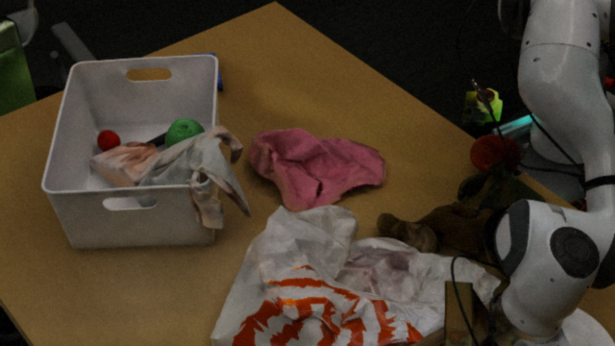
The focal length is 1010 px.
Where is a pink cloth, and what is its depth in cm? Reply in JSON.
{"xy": [286, 154], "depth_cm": 191.8}
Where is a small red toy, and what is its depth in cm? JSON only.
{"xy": [106, 141], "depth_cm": 195.5}
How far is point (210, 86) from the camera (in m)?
1.996
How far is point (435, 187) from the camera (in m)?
1.882
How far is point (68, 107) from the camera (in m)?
1.883
